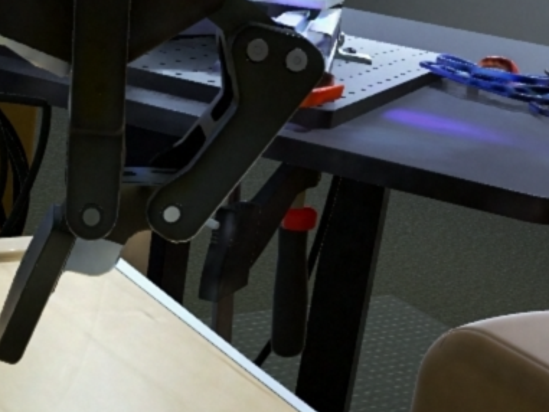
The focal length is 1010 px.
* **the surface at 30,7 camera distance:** 22.4 centimetres
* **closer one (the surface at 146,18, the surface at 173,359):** the surface at 146,18
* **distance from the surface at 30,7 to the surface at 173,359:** 19.0 centimetres
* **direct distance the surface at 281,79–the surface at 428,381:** 26.0 centimetres
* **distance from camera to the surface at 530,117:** 82.1 centimetres
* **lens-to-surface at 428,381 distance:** 46.4 centimetres
